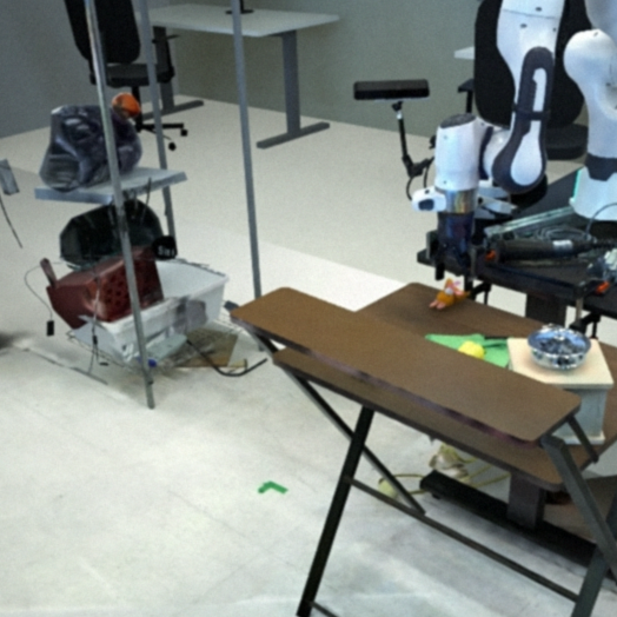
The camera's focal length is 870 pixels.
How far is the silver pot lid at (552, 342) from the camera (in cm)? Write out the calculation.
Physical size: about 9.7 cm
Edges: (528, 342), (590, 342)
Apparent size = 590 - 528 = 62 px
Distance = focal length * physical size / apparent size = 870 * 9.7 / 62 = 136.1 cm
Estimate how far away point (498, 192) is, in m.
1.950
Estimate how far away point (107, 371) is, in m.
3.142
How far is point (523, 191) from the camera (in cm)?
165.4
